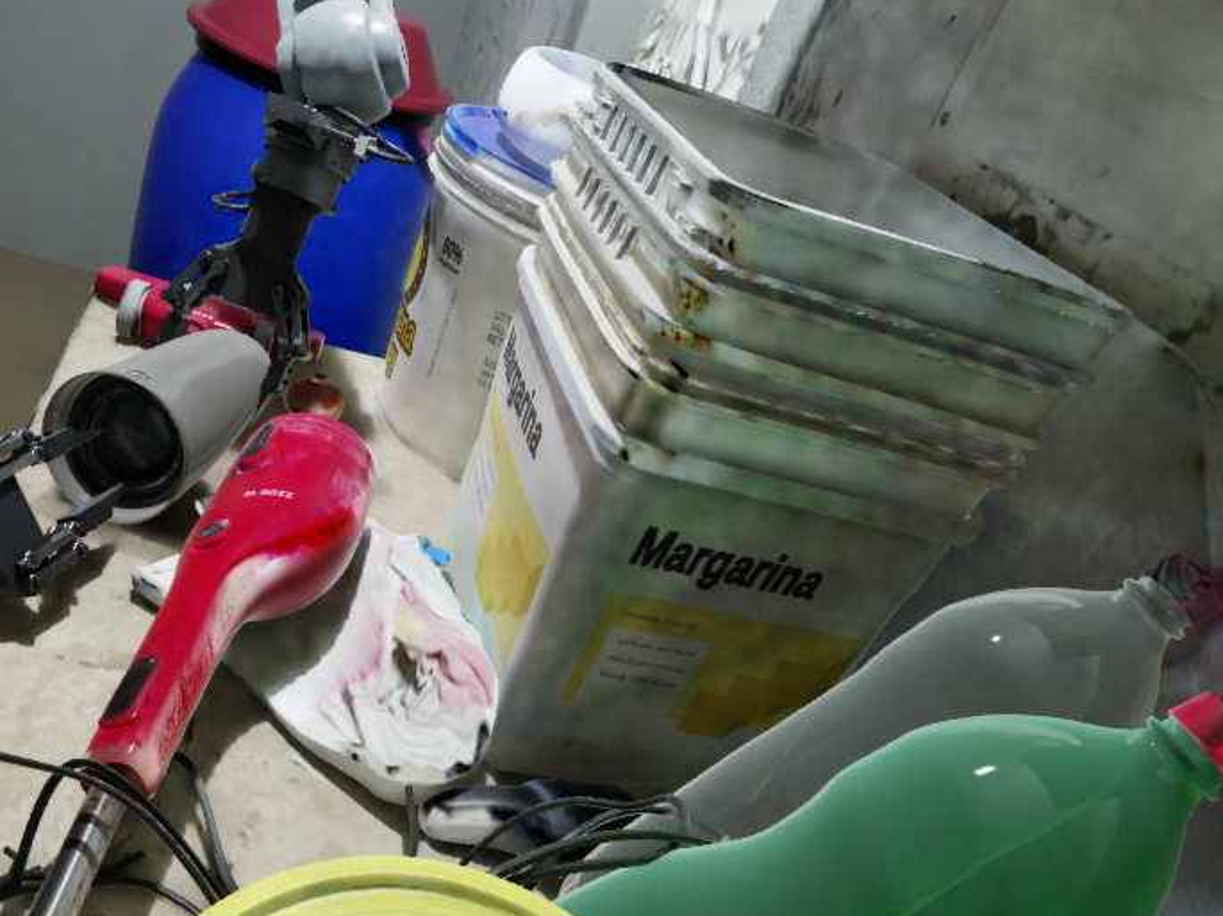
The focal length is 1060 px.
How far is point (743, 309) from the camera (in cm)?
49.2
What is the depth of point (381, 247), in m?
2.11
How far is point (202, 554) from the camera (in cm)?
60.5
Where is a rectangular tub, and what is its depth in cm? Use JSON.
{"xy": [652, 304], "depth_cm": 51.6}
